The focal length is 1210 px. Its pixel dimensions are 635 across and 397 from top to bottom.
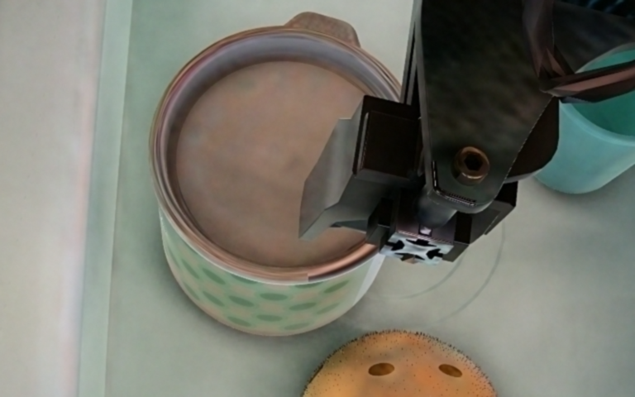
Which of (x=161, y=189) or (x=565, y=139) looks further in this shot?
(x=565, y=139)

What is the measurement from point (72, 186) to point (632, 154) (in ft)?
0.463

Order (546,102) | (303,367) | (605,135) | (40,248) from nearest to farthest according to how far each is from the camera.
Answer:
(546,102)
(40,248)
(605,135)
(303,367)

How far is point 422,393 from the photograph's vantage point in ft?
0.979

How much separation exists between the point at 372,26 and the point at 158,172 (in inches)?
4.42

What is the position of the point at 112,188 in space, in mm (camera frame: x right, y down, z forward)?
(-56, -3, 331)

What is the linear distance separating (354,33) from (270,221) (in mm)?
51

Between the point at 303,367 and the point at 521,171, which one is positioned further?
the point at 303,367

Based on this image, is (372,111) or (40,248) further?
(40,248)

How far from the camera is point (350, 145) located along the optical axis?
199mm

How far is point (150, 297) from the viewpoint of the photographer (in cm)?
33.4

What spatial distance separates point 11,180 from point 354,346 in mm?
95

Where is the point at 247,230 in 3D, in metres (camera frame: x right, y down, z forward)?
(-0.016, 0.007, 0.285)

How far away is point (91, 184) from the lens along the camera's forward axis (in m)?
0.287

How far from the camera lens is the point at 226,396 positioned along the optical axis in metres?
0.327

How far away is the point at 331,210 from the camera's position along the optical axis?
0.203m

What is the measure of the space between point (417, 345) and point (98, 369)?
0.081 metres

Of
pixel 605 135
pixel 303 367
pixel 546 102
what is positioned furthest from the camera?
pixel 303 367

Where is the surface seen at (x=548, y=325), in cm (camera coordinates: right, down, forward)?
(6.5, 3.6, 34.0)

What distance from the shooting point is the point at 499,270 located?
13.57 inches

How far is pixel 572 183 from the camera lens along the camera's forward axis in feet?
1.120

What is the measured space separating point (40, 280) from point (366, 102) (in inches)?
4.35

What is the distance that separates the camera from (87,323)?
28.4cm
